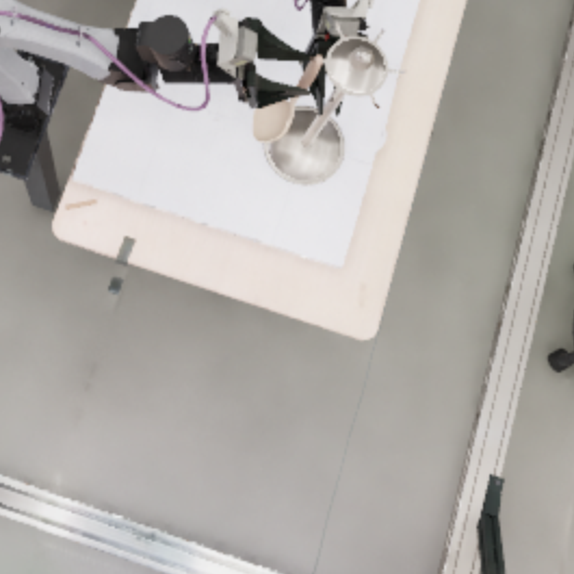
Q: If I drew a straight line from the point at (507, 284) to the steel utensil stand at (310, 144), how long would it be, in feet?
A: approx. 3 ft
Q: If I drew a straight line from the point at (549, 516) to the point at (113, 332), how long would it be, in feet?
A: approx. 4 ft
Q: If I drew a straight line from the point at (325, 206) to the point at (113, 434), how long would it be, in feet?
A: approx. 3 ft
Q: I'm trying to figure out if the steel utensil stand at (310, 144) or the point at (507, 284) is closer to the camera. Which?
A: the steel utensil stand at (310, 144)
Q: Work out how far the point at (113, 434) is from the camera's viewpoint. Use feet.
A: approx. 7 ft
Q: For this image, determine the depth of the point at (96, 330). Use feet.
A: approx. 7 ft
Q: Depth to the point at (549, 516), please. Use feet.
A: approx. 8 ft
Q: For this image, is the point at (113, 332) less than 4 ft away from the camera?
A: no
